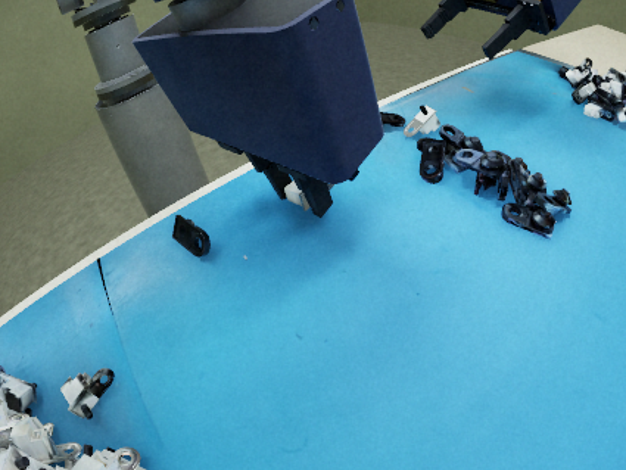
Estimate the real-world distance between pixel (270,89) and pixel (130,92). 21.1 inches
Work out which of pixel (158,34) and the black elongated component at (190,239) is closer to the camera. pixel (158,34)
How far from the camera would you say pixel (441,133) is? 11.5 inches
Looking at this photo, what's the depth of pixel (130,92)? 20.6 inches
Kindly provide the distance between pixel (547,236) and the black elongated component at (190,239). 10.6 inches
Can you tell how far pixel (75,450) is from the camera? 5.5 inches
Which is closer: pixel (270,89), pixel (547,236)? pixel (270,89)
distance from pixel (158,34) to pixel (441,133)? 9.6 inches
